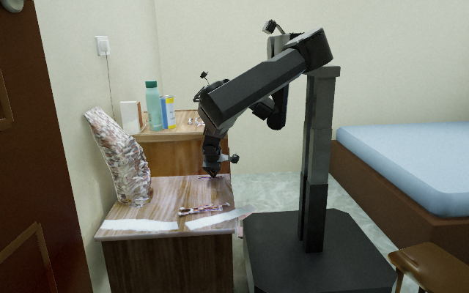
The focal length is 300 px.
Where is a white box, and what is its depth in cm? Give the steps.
Location: (130, 120)
Edges: (128, 101), (132, 133)
Size in pixels = √((132 − 128)² + (133 − 101)²) = 32 px
Physical size ≈ 12.9 cm
Distance = focal length × physical size / size in pixels = 300 × 12.9 / 32 = 120.9 cm
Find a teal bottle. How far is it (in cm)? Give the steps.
Location: (155, 114)
Edges: (151, 87), (156, 131)
Size in pixels = √((156 − 151)² + (131 − 87)²) = 44 px
Physical size ≈ 17.8 cm
Distance = focal length × physical size / size in pixels = 300 × 17.8 / 44 = 121.4 cm
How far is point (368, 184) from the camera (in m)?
2.093
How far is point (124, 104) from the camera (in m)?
1.201
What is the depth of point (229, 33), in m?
2.431
